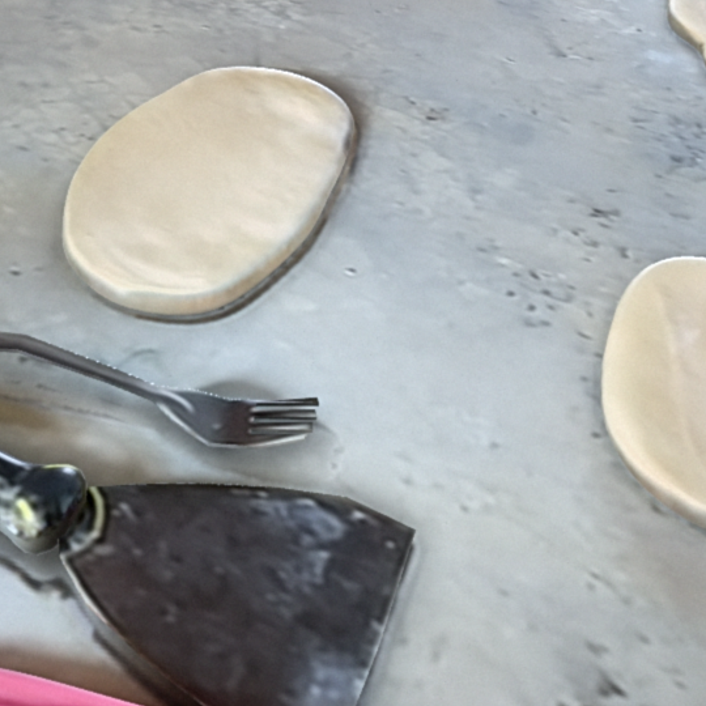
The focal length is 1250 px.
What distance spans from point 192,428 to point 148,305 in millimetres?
71

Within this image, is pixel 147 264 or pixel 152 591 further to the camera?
pixel 147 264

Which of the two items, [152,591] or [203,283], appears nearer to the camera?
[152,591]

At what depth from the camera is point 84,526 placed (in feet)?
1.36

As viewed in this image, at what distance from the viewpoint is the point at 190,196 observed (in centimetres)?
57.2

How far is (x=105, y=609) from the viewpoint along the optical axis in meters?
0.39

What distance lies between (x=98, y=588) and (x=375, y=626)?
0.09m

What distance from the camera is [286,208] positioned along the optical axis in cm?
58.1

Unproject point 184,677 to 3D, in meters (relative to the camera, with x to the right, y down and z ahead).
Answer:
(-0.050, 0.097, 0.383)

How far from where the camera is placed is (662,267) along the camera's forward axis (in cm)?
61.6

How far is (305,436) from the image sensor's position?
1.527 ft

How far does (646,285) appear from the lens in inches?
23.64

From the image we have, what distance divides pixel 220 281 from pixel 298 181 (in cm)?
9.4

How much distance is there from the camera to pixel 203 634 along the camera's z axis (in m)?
0.40

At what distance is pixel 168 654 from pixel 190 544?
4.4 centimetres

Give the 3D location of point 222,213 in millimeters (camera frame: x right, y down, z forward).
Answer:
(-59, -63, 568)
